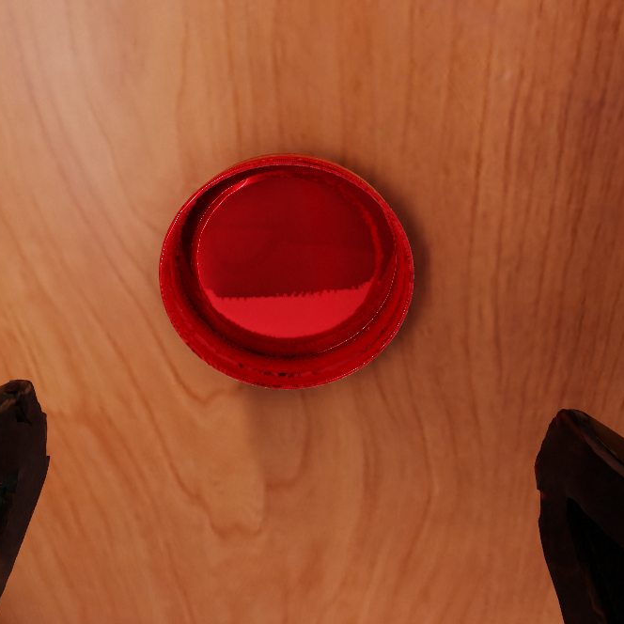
- the move, not forward, that aims the claw at the surface at [532, 570]?
- right 3.5 in / down 4.8 in
- Could you tell me how far to the left or right the surface at [397, 621] is from the fingers?
- right 1.7 in
- In the image from the wrist camera, what shift lines the gripper up on the surface at [550, 18]?
- right 2.2 in / up 2.4 in
- remaining fingertip advance to the red round lid at [297, 285]?
- 2.3 in
